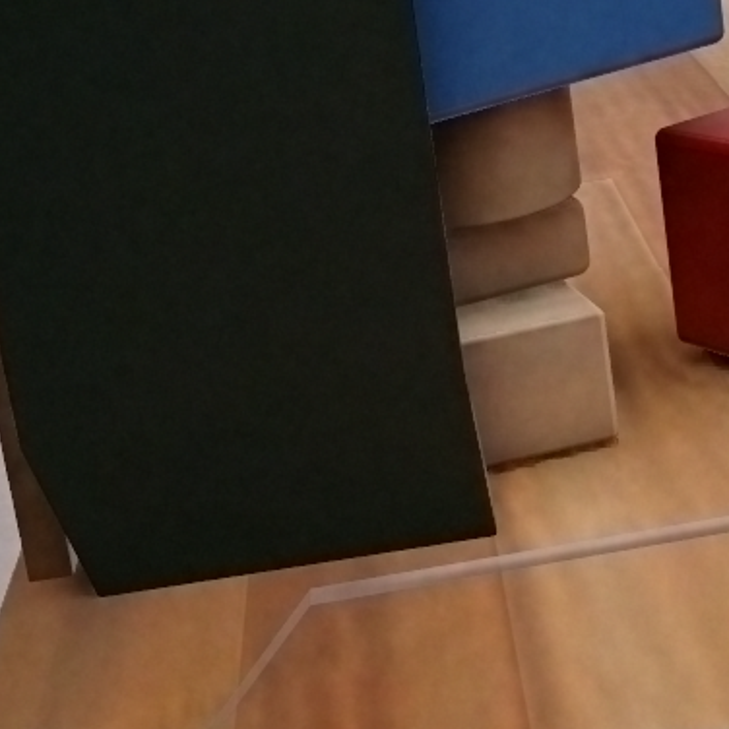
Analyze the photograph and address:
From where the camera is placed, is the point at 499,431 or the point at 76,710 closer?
the point at 76,710

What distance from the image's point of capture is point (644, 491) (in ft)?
0.75

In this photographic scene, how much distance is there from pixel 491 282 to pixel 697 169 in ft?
0.10

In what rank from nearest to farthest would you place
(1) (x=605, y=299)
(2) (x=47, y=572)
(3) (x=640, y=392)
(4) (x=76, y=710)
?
1. (4) (x=76, y=710)
2. (2) (x=47, y=572)
3. (3) (x=640, y=392)
4. (1) (x=605, y=299)

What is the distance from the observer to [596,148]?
14.75 inches

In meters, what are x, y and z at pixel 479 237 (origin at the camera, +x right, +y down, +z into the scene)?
(0.014, -0.015, 0.242)

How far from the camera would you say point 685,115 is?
38.8 centimetres

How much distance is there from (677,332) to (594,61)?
0.146ft

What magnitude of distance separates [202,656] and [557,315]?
0.06 m

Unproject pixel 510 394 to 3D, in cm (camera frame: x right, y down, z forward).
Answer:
(1.7, 0.3, 23.7)

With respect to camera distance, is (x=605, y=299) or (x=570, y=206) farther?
(x=605, y=299)

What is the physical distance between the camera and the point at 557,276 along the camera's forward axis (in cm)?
24.7

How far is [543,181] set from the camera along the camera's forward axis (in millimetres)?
239

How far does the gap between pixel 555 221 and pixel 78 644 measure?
76 millimetres

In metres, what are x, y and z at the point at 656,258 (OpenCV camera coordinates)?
(0.044, -0.016, 0.306)

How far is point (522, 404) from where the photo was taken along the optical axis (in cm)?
23.7

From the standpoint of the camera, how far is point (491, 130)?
23.5 centimetres

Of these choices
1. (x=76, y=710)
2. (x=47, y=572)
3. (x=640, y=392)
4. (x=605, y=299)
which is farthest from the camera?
(x=605, y=299)

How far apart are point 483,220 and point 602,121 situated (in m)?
0.16

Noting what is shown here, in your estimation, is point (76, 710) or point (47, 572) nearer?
point (76, 710)

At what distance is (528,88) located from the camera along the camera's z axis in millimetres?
232

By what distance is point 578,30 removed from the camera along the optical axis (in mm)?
233

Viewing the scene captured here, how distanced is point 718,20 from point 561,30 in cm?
2.3
